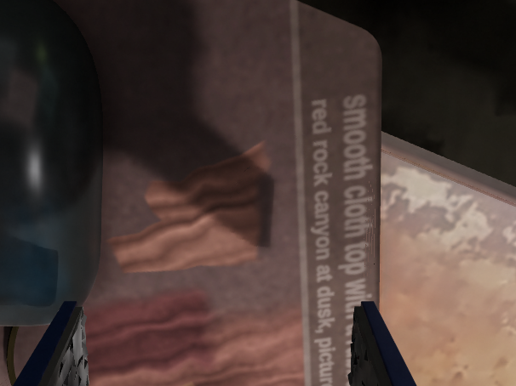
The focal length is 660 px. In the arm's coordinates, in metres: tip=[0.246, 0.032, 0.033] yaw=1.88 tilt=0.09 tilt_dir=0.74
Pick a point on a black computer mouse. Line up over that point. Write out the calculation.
Black computer mouse: pixel (31, 102)
Going straight down, the gripper lands at: (217, 258)
Offset right in the image ~ -0.050 m
Offset up in the image ~ 0.066 m
Image right, in the arm's axes = (cos(yaw), sin(yaw)) = (cos(1.88), sin(1.88)) = (-0.304, 0.953)
Image up, in the arm's axes = (-sin(yaw), cos(yaw)) = (-0.953, -0.304)
Move = offset right * image right + offset up * image up = -0.050 * (-0.304, 0.953) + 0.066 * (-0.953, -0.304) = (-0.048, -0.068) m
Target = tip + move = (0.246, 0.032) + (-0.048, -0.068) = (0.198, -0.036) m
Distance to move = sqrt((-0.048)**2 + (-0.068)**2) = 0.083 m
Lined up already (within 0.02 m)? 0.083 >= 0.02, so no
